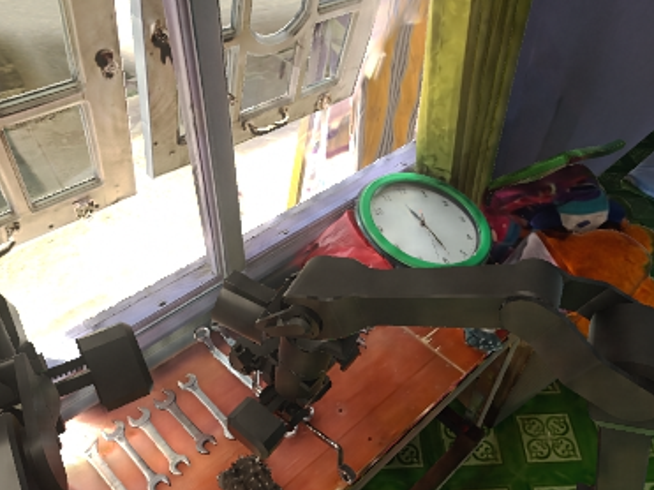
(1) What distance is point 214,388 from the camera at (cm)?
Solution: 74.0
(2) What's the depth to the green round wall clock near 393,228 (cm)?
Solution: 97.3
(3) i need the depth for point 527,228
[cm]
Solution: 130.8
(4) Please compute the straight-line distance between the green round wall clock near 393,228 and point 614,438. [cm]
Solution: 61.6
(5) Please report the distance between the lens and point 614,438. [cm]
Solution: 39.1
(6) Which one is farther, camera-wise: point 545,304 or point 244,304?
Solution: point 244,304
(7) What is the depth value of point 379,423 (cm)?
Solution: 70.8
